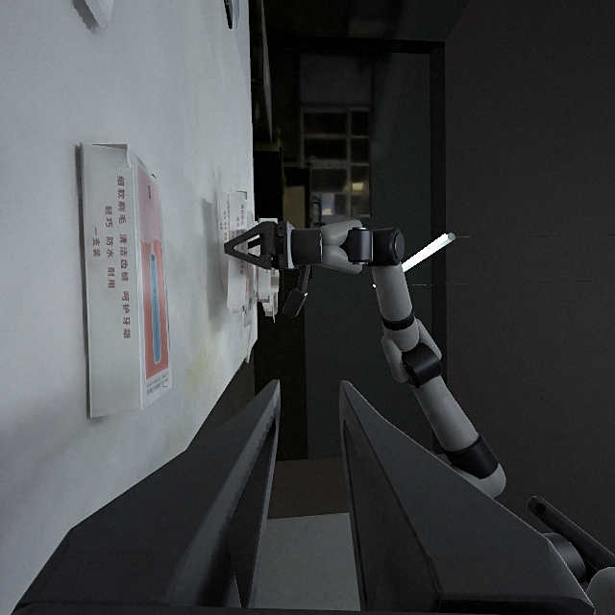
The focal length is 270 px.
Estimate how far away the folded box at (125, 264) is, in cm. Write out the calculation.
Physical size ≈ 17.3 cm
Endpoints: (121, 144), (131, 411)
Size in pixels = sqrt((131 - 121)^2 + (411 - 144)^2) = 267 px
Depth = focal length * physical size / size in pixels = 270 * 17.3 / 267 = 17.5 cm
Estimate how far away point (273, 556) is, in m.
0.401
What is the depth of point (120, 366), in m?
0.176
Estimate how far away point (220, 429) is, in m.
0.068
